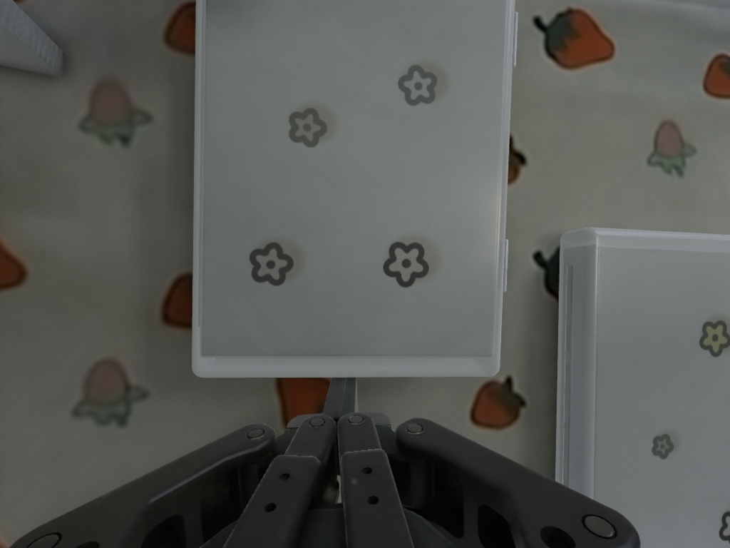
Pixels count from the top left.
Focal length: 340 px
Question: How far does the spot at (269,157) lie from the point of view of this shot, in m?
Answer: It's roughly 0.138 m from the lens.

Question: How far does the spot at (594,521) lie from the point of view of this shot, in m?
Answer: It's roughly 0.068 m from the lens.

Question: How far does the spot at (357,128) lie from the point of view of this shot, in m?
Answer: It's roughly 0.141 m from the lens.

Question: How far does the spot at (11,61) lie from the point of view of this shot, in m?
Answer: It's roughly 0.157 m from the lens.

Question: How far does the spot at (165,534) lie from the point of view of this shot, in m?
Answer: It's roughly 0.092 m from the lens.

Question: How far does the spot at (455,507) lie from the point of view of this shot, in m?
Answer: It's roughly 0.100 m from the lens.

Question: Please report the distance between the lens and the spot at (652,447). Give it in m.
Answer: It's 0.176 m away.

